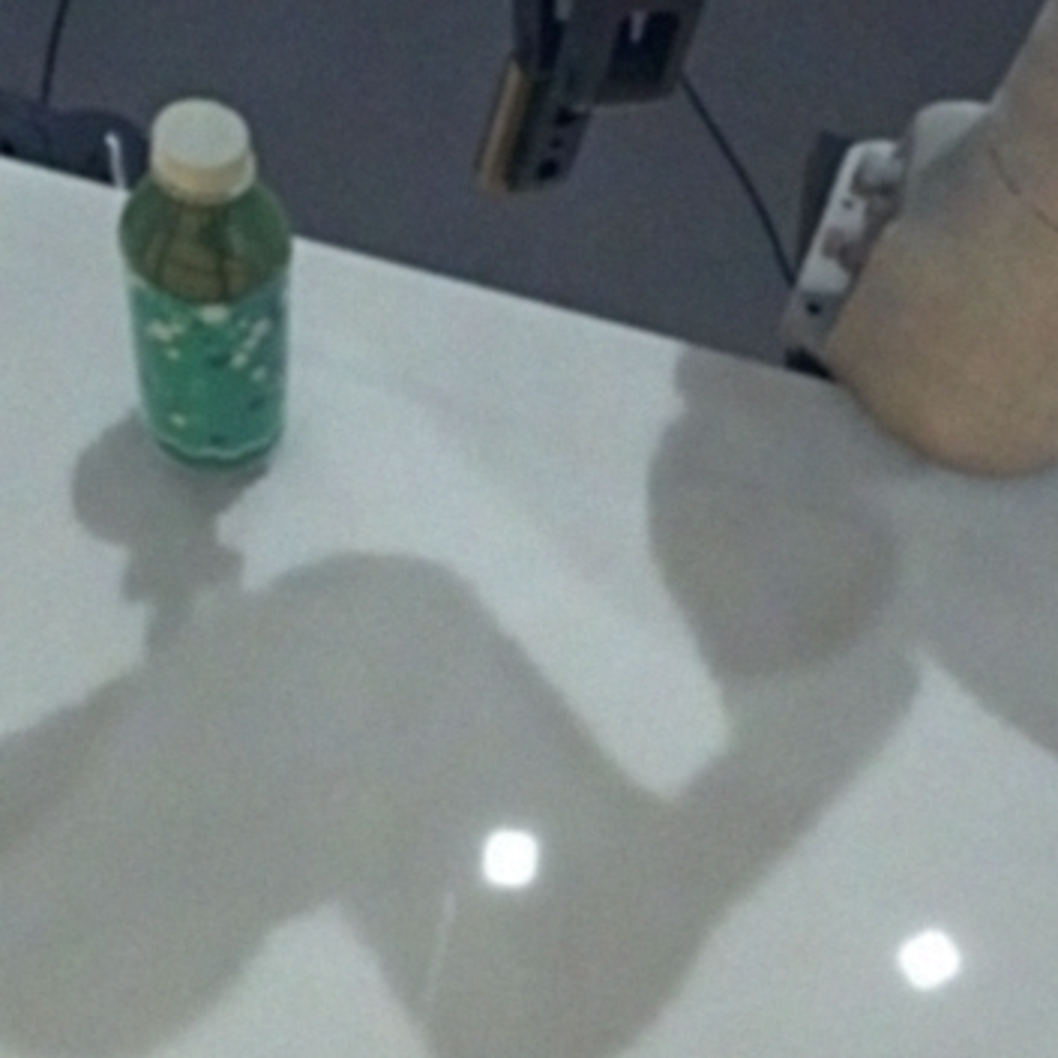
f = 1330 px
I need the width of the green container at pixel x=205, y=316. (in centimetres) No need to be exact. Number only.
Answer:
6
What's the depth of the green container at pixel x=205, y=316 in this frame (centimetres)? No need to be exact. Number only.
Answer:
45
